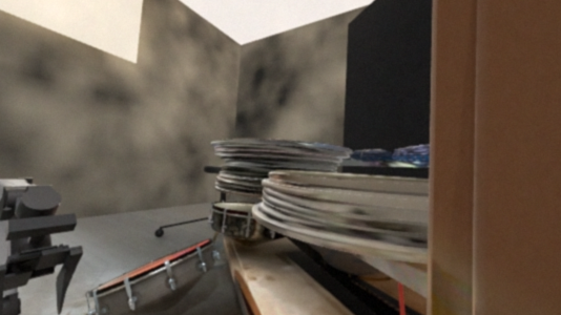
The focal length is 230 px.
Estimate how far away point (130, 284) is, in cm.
63.9
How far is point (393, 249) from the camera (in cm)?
22.6
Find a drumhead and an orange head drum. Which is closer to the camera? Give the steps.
Drumhead: pixel (357, 179), depth ≈ 25.8 cm
Orange head drum: pixel (180, 271), depth ≈ 70.4 cm
Comparison: 25.8 < 70.4
Closer: drumhead
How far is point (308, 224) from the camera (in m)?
0.271
